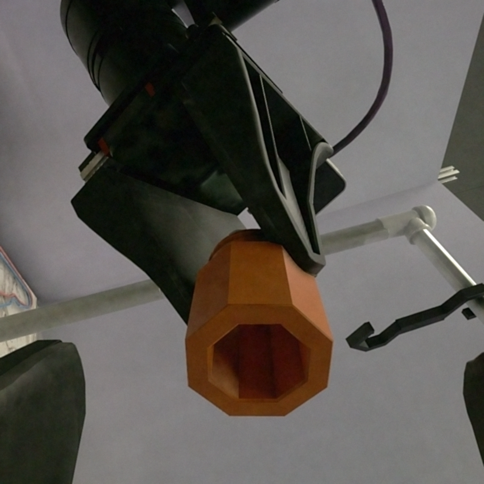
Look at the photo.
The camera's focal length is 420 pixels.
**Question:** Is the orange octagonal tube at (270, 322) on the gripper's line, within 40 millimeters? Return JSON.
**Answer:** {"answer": true}

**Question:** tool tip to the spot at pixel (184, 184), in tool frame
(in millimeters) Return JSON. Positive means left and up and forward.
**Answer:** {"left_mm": 32, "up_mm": 50, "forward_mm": 121}

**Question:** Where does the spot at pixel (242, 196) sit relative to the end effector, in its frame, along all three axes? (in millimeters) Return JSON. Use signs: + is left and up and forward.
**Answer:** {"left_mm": 5, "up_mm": 43, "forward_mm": 50}

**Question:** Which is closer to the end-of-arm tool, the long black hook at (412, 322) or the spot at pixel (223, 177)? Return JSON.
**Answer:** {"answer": "spot at pixel (223, 177)"}

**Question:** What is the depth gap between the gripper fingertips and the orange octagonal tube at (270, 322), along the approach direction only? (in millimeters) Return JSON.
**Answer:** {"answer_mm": 16}

